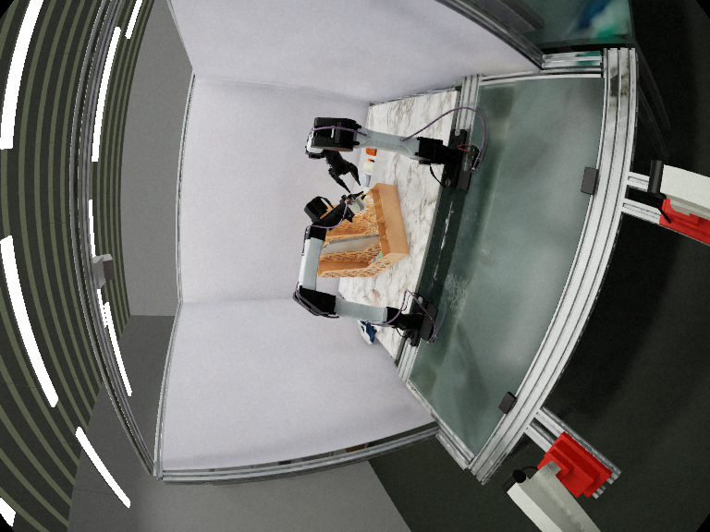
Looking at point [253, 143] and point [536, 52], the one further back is point [253, 143].
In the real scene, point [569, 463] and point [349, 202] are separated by 38.0 inches, point to point.
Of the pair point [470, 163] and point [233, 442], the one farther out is point [470, 163].
